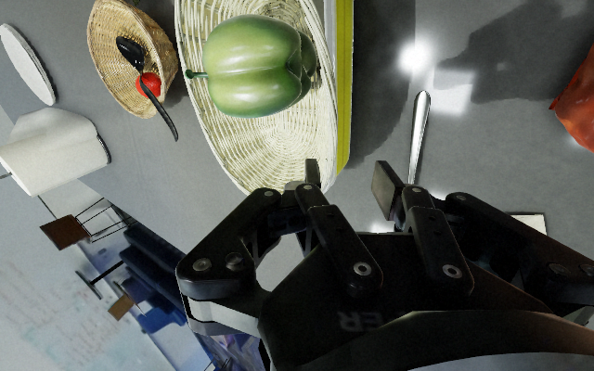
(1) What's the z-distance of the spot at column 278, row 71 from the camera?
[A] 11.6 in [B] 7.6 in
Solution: B
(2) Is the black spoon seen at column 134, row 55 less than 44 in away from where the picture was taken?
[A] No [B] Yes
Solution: B
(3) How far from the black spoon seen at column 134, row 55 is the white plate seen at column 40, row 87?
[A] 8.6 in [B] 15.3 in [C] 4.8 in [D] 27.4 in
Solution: D
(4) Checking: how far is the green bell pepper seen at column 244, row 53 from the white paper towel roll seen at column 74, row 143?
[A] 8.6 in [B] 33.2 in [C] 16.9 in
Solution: B
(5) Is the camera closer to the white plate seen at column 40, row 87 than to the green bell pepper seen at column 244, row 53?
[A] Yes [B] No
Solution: B
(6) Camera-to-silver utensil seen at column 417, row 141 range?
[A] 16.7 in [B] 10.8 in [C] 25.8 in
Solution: B
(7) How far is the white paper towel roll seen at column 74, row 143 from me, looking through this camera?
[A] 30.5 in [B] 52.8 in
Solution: A
